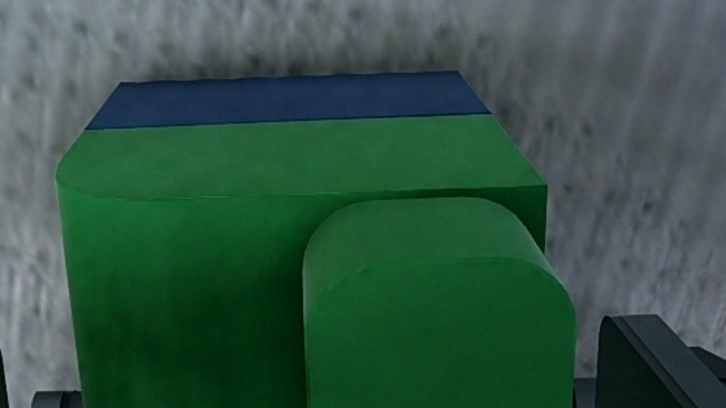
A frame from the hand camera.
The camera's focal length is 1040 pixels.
How far away from the viewer does pixel (x=530, y=122) sit? Roughly is fine. Say it as you would aloud.
Answer: twenty centimetres
I need the actual distance from pixel (x=181, y=64) to pixel (x=530, y=122), not the on-screen one. Roughly is fine. Say it as you would aloud.
Answer: seven centimetres
How far does pixel (x=595, y=183) lie from the point of view of this shot? Roughly is fine. Say it as you would aloud.
Answer: twenty centimetres
Tell me how far into the scene pixel (x=686, y=91) sits, measured from the camera. Roughly is fine. Say it as you would aloud.
Answer: twenty centimetres
I'm trying to figure out if pixel (x=181, y=64) or pixel (x=661, y=394) is closer to the camera. Which?
Answer: pixel (x=661, y=394)
Quick one: pixel (x=656, y=277) nearer the lens than pixel (x=554, y=286)?
Answer: no
